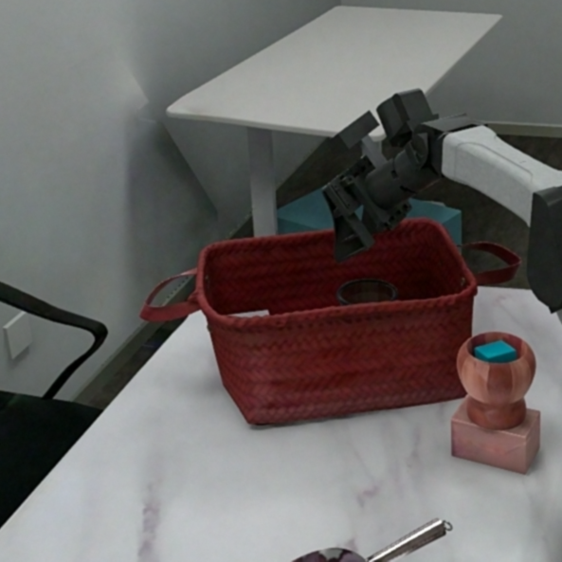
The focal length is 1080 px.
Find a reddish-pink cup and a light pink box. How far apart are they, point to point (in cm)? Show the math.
Reddish-pink cup: at (488, 388), depth ≈ 130.3 cm
Light pink box: at (502, 445), depth ≈ 134.4 cm
Gap across the image ≈ 8.3 cm
Depth gap = 134.4 - 130.3 = 4.1 cm
Total distance = sqrt(gap across the image^2 + depth gap^2) = sqrt(8.3^2 + 4.1^2) = 9.3 cm
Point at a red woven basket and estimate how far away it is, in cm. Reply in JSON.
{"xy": [414, 344], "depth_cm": 145.8}
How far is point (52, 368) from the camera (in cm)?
270.8
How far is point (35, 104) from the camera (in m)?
2.550
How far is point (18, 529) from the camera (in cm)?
130.6
